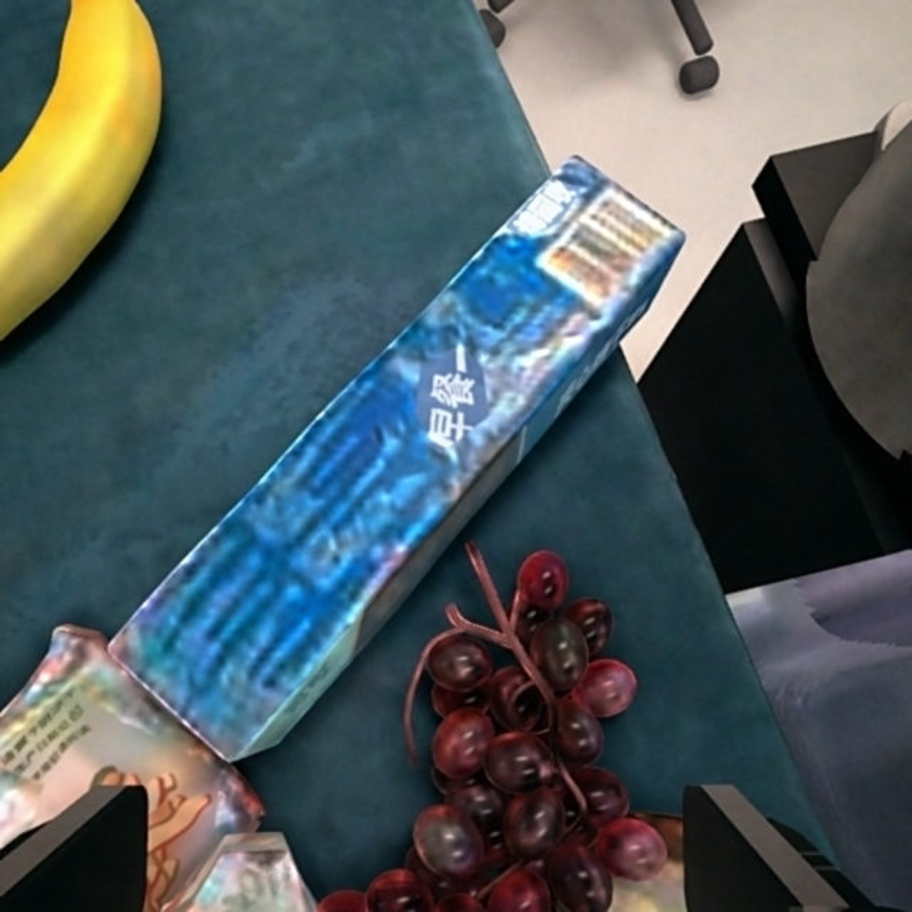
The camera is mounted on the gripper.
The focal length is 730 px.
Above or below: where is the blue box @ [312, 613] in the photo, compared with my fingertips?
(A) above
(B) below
(A)
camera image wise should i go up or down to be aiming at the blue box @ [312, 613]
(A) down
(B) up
(B)
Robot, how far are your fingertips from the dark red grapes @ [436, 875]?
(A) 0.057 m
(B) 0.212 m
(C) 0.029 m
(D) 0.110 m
(D)
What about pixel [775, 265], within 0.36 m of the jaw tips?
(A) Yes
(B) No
(A)
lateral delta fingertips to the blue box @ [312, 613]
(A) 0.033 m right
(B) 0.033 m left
(B)
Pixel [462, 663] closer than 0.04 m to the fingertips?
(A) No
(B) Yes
(A)
